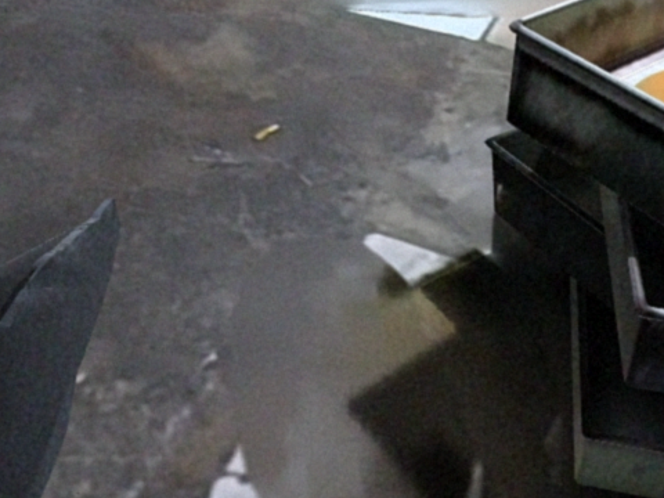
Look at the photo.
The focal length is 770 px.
The surface at (x=529, y=234) lies at roughly 0.612 m from the camera.
From where the picture was taken, the surface at (x=18, y=317) is about 0.085 m away.
The surface at (x=625, y=101) is at a depth of 0.395 m.
The distance from the camera to the surface at (x=645, y=484) is 0.527 m.
The surface at (x=601, y=245) lies at a distance from the surface at (x=614, y=208) of about 0.069 m.
Going straight from the surface at (x=645, y=484) to the surface at (x=18, y=325) covers 0.528 m.
